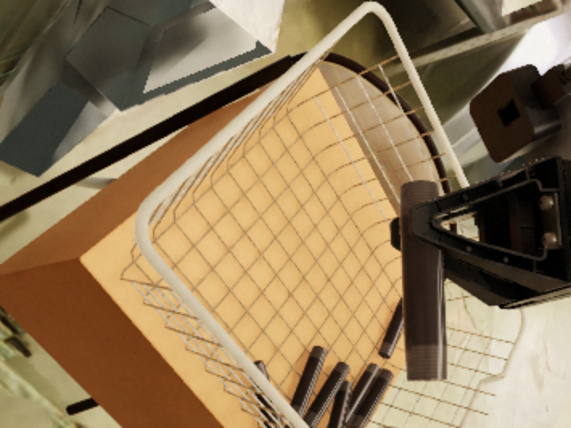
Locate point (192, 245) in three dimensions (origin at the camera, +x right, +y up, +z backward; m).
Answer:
(-0.096, -0.037, -0.660)

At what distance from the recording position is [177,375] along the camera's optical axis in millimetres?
622

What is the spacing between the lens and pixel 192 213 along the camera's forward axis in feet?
2.19

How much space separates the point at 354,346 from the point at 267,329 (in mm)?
148

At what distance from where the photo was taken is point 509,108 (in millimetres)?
361

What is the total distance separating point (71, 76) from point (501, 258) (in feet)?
2.62

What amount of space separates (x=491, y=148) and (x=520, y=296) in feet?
0.31

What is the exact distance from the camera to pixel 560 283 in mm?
269

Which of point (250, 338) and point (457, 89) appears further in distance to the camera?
point (457, 89)

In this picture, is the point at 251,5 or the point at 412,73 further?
the point at 251,5

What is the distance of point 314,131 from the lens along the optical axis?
814 mm

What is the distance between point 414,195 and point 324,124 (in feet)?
1.80

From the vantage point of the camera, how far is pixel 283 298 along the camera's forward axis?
0.73 m

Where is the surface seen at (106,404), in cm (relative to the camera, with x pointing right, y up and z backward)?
(-23.6, -25.9, -81.7)

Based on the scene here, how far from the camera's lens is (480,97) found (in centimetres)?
34.9

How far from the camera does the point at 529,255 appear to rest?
0.28m

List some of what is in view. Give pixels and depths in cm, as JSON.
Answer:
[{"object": "sheet metal fitting", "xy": [44, 116], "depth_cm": 134.4}, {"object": "white wire basket", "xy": [139, 230], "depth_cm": 44.7}, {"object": "grey-white metal duct", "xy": [245, 12], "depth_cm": 78.3}]

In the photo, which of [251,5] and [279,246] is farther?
[251,5]
